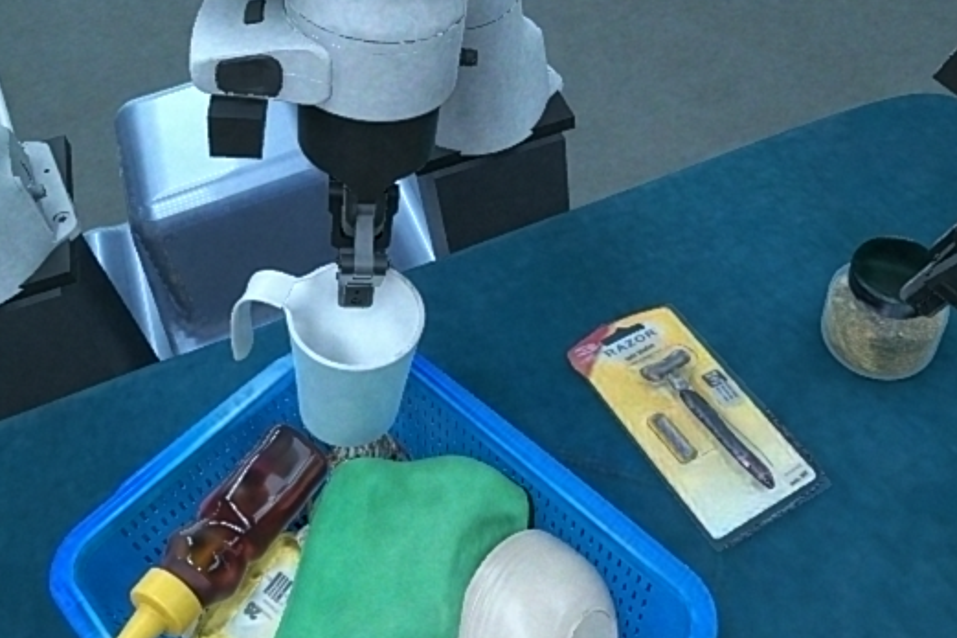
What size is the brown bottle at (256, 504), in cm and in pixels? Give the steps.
True span ≈ 11.7 cm
Opposite edges: (183, 584), (313, 443)
Span in pixels = sqrt((313 - 183)^2 + (584 - 443)^2) = 192 px
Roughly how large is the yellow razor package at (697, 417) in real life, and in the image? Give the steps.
True span ≈ 20.1 cm
Opposite edges: (621, 318), (775, 518)
Span in pixels = sqrt((775 - 621)^2 + (518 - 318)^2) = 252 px
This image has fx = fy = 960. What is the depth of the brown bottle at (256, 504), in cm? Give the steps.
Distance = focal length * true span / span in pixels = 960 * 11.7 / 192 = 58.5 cm
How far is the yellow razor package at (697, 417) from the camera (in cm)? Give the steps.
Distance = focal length * true span / span in pixels = 960 * 20.1 / 252 = 76.6 cm
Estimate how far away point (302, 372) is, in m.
0.57
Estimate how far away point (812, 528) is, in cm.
67.9
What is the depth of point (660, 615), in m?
0.58
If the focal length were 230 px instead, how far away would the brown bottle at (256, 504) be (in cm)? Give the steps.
Distance = focal length * true span / span in pixels = 230 * 11.7 / 192 = 14.0 cm
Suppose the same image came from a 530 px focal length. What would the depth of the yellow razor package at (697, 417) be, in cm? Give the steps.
Distance = focal length * true span / span in pixels = 530 * 20.1 / 252 = 42.3 cm
